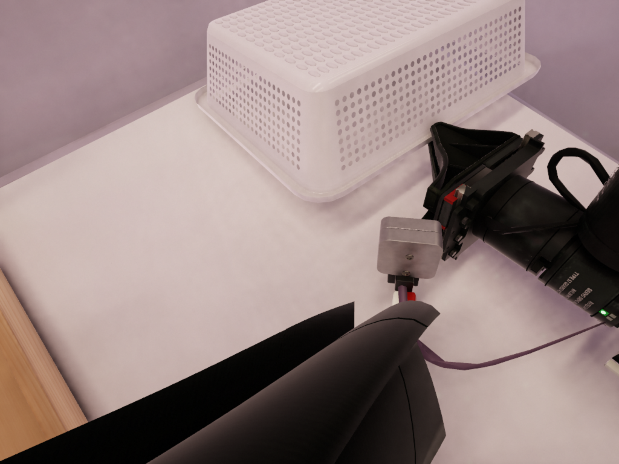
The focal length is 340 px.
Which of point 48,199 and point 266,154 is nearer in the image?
point 266,154

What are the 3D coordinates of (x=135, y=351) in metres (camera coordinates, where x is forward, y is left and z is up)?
(0.320, 0.161, -0.111)

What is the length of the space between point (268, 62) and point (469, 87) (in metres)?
0.209

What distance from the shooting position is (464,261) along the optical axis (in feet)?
1.153

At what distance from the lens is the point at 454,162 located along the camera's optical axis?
301mm

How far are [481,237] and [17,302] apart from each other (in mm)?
432

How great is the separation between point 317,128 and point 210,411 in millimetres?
243

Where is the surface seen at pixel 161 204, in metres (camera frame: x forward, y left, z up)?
(0.396, 0.170, 0.032)

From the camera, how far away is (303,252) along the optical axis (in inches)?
14.25

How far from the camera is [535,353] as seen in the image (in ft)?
1.012

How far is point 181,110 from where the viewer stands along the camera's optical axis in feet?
1.531

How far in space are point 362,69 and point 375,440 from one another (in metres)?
0.274

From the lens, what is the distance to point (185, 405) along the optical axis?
65mm

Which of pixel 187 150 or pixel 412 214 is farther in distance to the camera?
pixel 187 150

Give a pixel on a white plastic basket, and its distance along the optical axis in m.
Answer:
[301,44], 0.306 m

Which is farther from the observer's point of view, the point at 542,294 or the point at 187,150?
the point at 187,150

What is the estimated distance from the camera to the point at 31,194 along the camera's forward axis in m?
0.408

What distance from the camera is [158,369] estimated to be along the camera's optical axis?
31.2 centimetres
